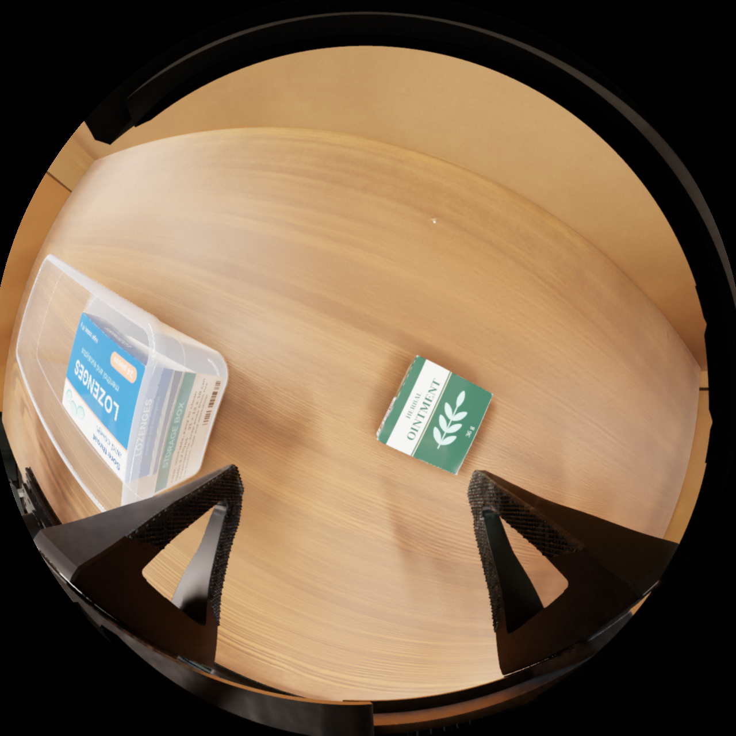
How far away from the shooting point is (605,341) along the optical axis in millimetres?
200

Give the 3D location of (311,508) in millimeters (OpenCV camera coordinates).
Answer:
(-45, 111, 181)

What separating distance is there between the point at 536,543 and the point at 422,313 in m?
0.178

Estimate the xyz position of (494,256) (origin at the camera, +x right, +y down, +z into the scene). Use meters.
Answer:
(0.118, -0.105, 0.208)

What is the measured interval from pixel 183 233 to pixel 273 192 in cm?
11.3

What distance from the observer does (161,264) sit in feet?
0.676

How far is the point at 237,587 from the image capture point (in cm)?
16.8

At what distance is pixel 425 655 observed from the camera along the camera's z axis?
0.157 meters

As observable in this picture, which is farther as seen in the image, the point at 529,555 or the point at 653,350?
the point at 653,350

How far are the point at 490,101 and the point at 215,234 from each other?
299 mm

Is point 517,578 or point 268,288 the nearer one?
point 517,578

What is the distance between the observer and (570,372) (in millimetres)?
196

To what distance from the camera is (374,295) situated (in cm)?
20.2

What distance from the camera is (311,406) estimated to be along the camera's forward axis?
0.191m

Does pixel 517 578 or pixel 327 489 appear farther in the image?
pixel 327 489

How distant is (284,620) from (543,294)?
0.417 metres

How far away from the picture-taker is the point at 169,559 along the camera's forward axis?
0.168 metres
